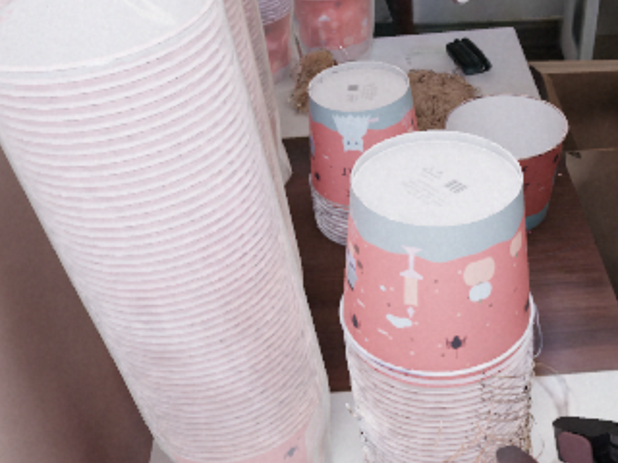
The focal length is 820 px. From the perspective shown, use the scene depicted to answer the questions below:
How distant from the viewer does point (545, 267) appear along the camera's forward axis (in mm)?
1050

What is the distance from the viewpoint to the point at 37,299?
793 mm

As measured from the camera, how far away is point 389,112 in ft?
3.363

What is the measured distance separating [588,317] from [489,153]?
1.346 feet

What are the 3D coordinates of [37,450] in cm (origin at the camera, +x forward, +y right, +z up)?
(76.3, -24.1, -19.9)

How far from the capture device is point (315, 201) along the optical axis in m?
1.149

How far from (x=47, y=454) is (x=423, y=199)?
17.11 inches

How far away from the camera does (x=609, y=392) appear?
872mm

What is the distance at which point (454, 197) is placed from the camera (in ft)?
1.990

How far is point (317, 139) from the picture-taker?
1074 millimetres

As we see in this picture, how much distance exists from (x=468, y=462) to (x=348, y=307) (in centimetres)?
18.4

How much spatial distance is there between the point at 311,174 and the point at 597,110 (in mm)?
733

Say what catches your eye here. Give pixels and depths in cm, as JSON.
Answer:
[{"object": "stacked paper buckets", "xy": [425, 276], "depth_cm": 58.8}]

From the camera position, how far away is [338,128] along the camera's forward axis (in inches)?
40.77

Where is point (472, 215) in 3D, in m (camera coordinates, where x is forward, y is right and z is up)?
(0.587, 0.119, 0.012)
